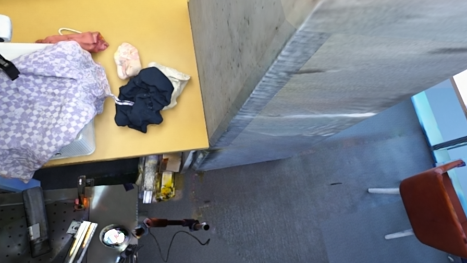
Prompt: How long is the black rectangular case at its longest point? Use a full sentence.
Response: Along its longest axis, the black rectangular case measures 198 mm.

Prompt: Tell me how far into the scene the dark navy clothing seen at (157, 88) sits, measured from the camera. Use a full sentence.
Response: The range from the camera to the dark navy clothing seen at (157, 88) is 1053 mm.

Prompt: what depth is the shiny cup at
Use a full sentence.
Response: From the viewpoint of this photo, the shiny cup is 815 mm away.

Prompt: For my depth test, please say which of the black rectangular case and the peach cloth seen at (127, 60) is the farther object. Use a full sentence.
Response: Comparing how far the black rectangular case and the peach cloth seen at (127, 60) are from the camera, the farther is the peach cloth.

